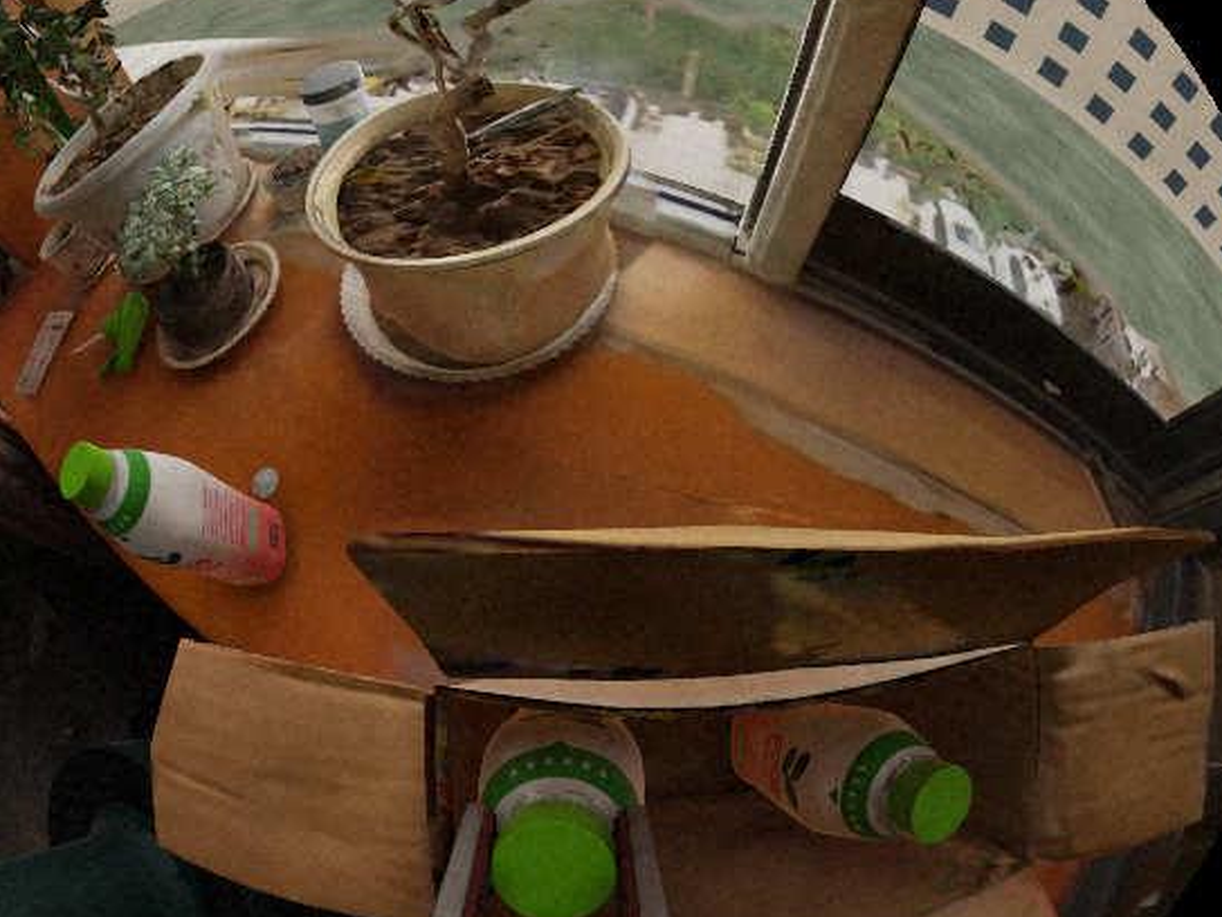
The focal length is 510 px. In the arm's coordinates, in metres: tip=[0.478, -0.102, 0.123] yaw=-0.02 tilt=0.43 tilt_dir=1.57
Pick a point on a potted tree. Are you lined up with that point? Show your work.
Potted tree: at (513, 230)
Going straight down, the gripper lands at: (566, 730)
Offset right in the picture ≈ -0.033 m
Offset up in the picture ≈ 0.283 m
Picture right, in the arm's axes = (cos(yaw), sin(yaw)) = (cos(-0.02), sin(-0.02)) = (1.000, -0.020)
Picture up, in the arm's axes = (-sin(yaw), cos(yaw)) = (0.020, 1.000)
Move = offset right * picture right + offset up * picture up = -0.033 * (1.000, -0.020) + 0.283 * (0.020, 1.000) = (-0.027, 0.284) m
Target = tip + move = (0.478, -0.102) + (-0.027, 0.284) = (0.451, 0.182) m
Distance to move = sqrt((-0.027)^2 + 0.284^2) = 0.285 m
Lined up (within 0.02 m)? 0.285 >= 0.02, so no
